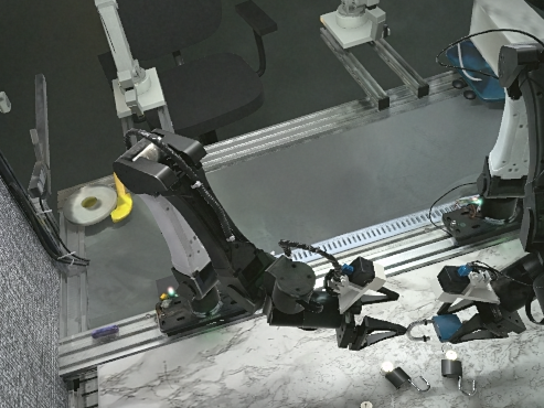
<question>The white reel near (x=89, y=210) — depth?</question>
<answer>around 136.9 cm</answer>
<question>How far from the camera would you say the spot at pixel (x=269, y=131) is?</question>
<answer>around 154.2 cm</answer>
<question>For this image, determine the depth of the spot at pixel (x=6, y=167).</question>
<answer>around 105.2 cm</answer>
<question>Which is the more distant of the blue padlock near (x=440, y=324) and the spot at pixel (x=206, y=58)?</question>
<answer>the spot at pixel (x=206, y=58)</answer>
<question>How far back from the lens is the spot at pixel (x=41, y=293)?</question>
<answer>around 111.3 cm</answer>
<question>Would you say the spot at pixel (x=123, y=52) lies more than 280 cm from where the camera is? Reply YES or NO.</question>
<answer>NO</answer>
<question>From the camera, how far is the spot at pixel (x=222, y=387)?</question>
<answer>around 101.7 cm</answer>
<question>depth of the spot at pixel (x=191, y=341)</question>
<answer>around 109.6 cm</answer>
